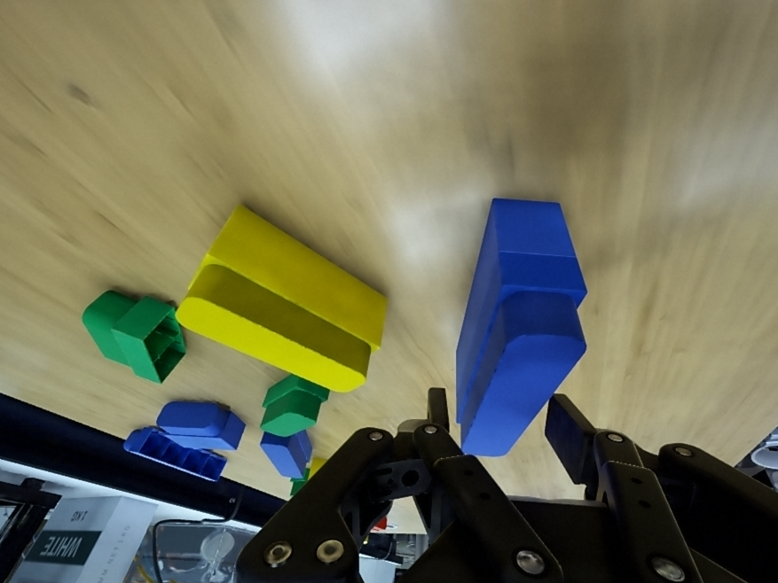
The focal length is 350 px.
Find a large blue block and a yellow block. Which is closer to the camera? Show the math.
Large blue block: at (519, 221), depth ~ 14.9 cm
Yellow block: at (333, 313), depth ~ 18.3 cm
Comparison: 14.9 < 18.3
Closer: large blue block
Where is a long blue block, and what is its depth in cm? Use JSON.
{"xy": [522, 324], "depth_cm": 11.8}
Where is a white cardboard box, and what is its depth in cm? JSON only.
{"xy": [76, 577], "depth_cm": 54.7}
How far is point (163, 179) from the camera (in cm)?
16.4
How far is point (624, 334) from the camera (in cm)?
23.1
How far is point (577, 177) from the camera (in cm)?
15.0
